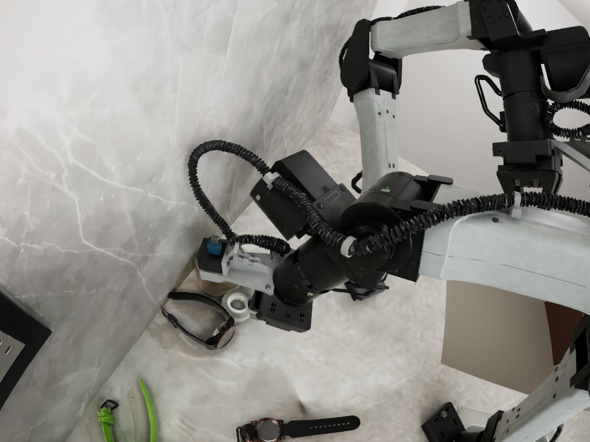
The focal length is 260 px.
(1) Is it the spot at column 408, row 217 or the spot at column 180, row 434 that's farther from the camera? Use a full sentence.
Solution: Seen from the camera, of the spot at column 408, row 217 and the spot at column 180, row 434 the further one is the spot at column 180, row 434.
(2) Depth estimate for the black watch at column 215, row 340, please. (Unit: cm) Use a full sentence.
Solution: Judging by eye, the black watch at column 215, row 340 is 32 centimetres from the camera.
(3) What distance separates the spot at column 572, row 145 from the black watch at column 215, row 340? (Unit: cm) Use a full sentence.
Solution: The distance of the spot at column 572, row 145 from the black watch at column 215, row 340 is about 48 centimetres.
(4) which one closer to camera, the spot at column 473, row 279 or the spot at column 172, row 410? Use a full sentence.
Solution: Of the spot at column 473, row 279 and the spot at column 172, row 410, the one in front from the camera's view is the spot at column 473, row 279.
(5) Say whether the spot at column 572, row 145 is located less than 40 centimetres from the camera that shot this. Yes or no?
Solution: yes
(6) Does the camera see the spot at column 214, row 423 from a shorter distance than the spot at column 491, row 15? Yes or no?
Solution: no
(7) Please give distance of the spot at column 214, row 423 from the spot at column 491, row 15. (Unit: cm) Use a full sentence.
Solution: distance from the spot at column 214, row 423 to the spot at column 491, row 15 is roughly 60 centimetres
